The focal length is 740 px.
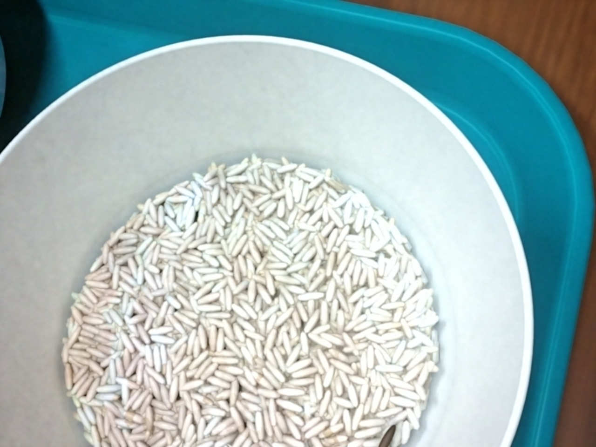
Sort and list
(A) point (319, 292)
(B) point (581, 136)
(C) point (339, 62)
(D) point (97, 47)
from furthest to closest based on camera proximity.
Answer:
(D) point (97, 47) > (B) point (581, 136) > (A) point (319, 292) > (C) point (339, 62)

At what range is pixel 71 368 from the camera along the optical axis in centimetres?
18.3

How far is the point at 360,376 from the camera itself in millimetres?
173

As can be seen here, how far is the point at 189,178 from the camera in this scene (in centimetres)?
19.9

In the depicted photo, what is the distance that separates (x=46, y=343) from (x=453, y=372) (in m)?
0.098

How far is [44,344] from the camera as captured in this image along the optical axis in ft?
0.590

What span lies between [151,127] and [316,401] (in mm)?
76

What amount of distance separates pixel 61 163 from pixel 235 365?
2.45 inches

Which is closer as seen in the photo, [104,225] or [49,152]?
[49,152]

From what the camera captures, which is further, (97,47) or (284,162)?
(97,47)

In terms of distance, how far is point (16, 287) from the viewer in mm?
172

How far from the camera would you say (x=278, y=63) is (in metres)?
0.165

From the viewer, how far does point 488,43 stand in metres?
0.190

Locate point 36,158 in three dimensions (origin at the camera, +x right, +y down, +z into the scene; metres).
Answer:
(-0.058, -0.015, 0.166)

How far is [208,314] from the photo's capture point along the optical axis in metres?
0.179

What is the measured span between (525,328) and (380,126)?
57 mm

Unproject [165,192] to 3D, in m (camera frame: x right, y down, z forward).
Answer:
(-0.035, -0.008, 0.194)

